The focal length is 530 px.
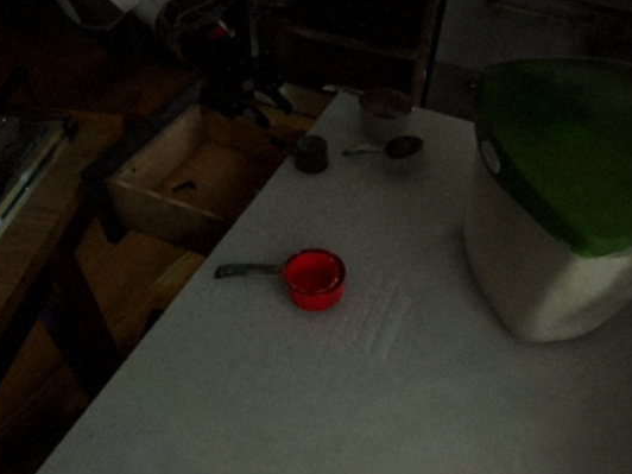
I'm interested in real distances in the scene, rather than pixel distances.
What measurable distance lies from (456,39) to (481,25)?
0.102 metres

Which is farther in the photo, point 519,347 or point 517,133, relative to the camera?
point 519,347

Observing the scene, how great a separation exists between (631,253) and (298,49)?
75.22 inches

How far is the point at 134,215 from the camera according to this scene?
35.45 inches

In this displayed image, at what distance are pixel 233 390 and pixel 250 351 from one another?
0.159 feet

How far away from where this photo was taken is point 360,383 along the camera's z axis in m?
0.557

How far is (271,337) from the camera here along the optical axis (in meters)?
0.594

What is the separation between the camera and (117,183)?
33.99 inches

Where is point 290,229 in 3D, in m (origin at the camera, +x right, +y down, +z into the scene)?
(-0.034, -0.009, 0.709)

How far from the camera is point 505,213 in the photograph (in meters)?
0.523

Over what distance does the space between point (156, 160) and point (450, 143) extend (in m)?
0.513

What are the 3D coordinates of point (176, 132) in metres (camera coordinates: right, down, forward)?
(-0.254, -0.191, 0.987)

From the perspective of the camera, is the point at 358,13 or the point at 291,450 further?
the point at 358,13

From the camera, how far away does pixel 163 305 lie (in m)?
1.725

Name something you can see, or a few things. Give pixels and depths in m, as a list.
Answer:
- small metal measuring cup [399, 146]: 0.802 m
- white compost bin [599, 137]: 0.489 m
- large red measuring cup [318, 302]: 0.598 m
- large metal measuring cup [378, 105]: 0.884 m

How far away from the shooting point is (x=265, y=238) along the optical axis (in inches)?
27.48

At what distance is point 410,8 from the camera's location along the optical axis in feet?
6.093

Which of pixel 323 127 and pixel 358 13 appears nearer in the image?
pixel 323 127
